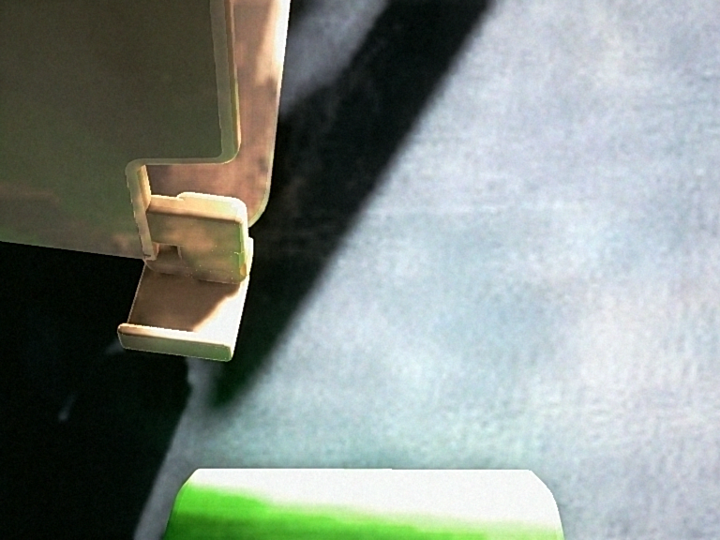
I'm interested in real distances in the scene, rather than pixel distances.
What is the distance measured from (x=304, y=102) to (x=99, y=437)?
0.075 meters

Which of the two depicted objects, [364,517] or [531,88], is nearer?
[364,517]

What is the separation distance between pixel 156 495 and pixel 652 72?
12.6 cm

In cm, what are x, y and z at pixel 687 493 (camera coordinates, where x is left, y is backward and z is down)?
(-6.3, -16.2, 4.3)

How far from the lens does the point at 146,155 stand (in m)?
0.123

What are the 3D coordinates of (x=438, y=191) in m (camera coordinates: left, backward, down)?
(-0.015, -0.163, -0.015)

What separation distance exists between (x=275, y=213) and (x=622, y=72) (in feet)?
0.239

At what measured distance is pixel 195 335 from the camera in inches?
5.47

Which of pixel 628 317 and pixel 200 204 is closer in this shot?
pixel 200 204

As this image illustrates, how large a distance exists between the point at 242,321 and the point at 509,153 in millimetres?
61

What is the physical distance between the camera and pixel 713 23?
0.164m

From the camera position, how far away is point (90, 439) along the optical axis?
161 mm

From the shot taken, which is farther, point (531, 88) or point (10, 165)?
point (531, 88)

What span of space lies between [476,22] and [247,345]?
7.7 cm

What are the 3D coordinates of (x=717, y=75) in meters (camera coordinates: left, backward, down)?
(-0.070, -0.164, -0.038)

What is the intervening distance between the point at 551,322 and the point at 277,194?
0.192 feet

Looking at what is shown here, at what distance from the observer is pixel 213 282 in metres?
0.149

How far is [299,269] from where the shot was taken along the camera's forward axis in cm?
16.2

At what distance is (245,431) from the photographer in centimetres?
16.1

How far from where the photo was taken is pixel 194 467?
0.161 m

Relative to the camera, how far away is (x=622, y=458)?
0.531 ft
